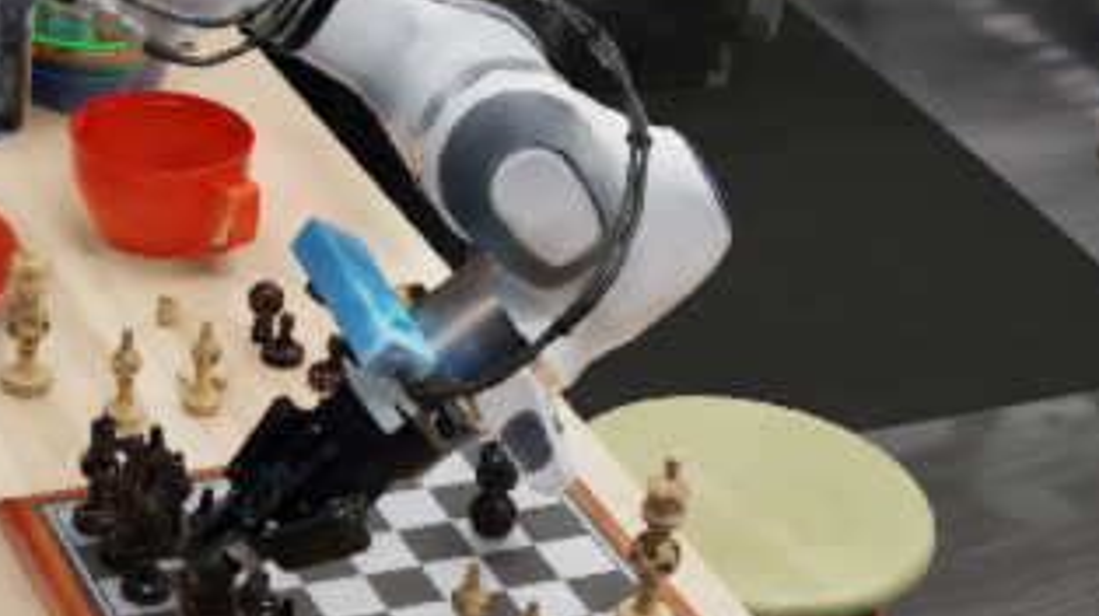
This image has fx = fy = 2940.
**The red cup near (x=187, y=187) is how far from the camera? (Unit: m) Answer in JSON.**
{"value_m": 2.12}

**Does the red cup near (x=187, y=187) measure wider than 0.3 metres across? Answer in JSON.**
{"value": false}

